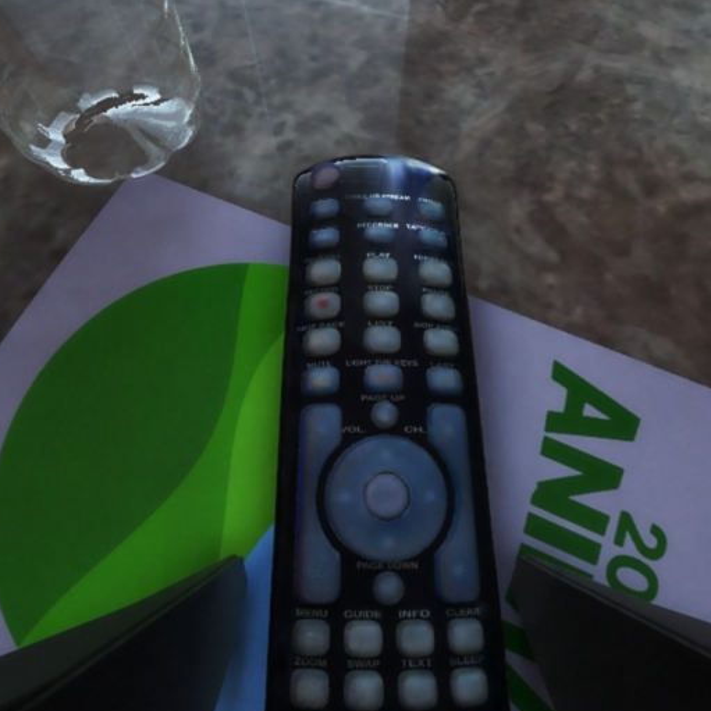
What's the 3D distance the black remote control at <398, 457> to point <320, 166>?
8.4 cm.
Who is nearer to the camera, the black remote control at <398, 457> or point <320, 166>?
The black remote control at <398, 457>.
the camera and point <34, 500> less than 30 cm apart?
Yes.
Could you estimate how far point <342, 683> is from the camera?
7.7 cm.
How far is point <342, 683> located from point <223, 394>?
7.6 cm.
Tell me: point <665, 363> or point <388, 273>, which is nearer the camera?
Point <388, 273>.
how far point <665, 363> from point <388, 273>
9.2 cm.
